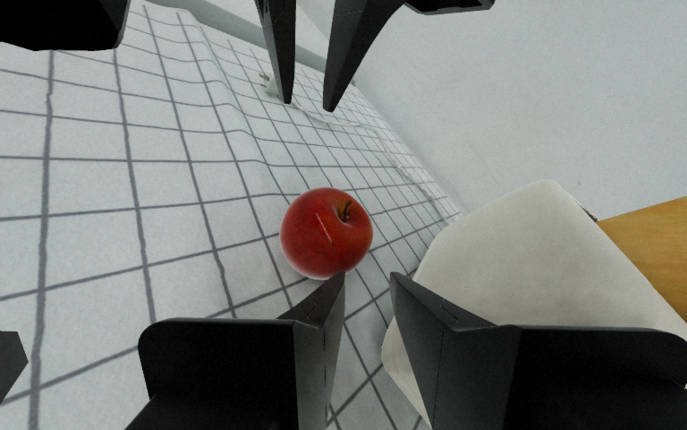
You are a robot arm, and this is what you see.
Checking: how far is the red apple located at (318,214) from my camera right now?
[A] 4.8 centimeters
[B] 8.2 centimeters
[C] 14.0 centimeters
[C]
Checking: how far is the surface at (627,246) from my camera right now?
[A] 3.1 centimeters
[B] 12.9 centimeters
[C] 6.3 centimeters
[B]
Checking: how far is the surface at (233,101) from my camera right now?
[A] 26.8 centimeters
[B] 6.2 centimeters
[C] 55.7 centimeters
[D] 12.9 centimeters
[A]
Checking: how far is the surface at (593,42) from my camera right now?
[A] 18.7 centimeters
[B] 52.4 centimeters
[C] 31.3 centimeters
[C]
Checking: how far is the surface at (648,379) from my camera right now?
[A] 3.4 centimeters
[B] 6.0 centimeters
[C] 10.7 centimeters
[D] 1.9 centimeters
[A]
